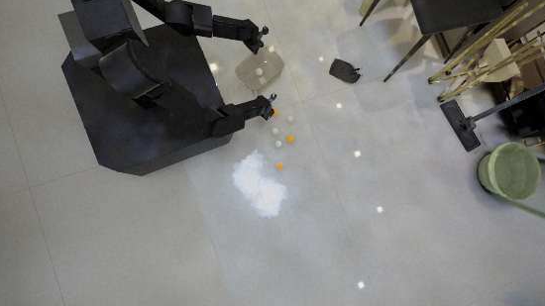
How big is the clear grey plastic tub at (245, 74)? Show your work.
True span ≈ 26.1 cm
Edge pixels: (242, 85), (278, 54)
Span in pixels = √((278 − 242)² + (85 − 54)²) = 48 px
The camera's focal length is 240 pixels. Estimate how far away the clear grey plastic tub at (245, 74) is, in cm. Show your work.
Distance from the camera = focal length × true span / span in pixels = 240 × 26.1 / 48 = 130.5 cm
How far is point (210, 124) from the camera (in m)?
0.959
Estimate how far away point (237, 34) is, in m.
1.139
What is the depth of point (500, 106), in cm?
135.4
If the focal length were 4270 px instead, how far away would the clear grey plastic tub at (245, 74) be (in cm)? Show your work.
Distance from the camera = focal length × true span / span in pixels = 4270 × 26.1 / 48 = 2321.8 cm
